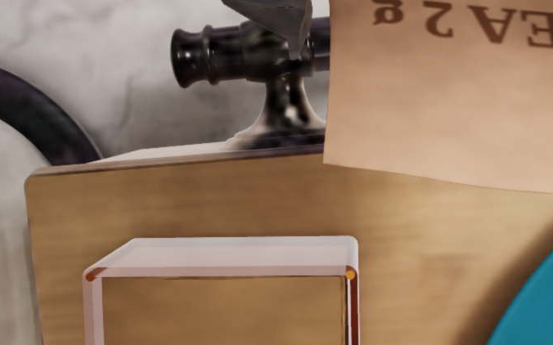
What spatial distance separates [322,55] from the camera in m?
0.339

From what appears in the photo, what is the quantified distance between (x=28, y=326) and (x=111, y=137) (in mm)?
120

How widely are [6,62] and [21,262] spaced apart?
13.8cm

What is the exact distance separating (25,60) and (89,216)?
0.165 metres

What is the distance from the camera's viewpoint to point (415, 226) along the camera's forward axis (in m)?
0.299

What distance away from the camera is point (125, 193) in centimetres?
30.7

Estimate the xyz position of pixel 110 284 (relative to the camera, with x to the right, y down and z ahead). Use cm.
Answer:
(-4.8, 3.3, 25.9)

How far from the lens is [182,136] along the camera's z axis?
0.441 m

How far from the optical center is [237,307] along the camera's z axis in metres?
0.255

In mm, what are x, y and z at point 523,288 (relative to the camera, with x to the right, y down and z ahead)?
(76, 35, 274)

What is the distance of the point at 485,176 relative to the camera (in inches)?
6.60

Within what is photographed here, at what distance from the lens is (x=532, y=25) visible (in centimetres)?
17.7

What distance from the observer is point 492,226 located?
0.972 ft

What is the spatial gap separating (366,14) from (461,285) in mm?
145

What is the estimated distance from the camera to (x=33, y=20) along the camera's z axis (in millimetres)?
443

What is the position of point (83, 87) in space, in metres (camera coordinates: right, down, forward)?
(-0.096, -0.042, 0.443)

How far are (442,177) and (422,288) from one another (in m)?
0.139
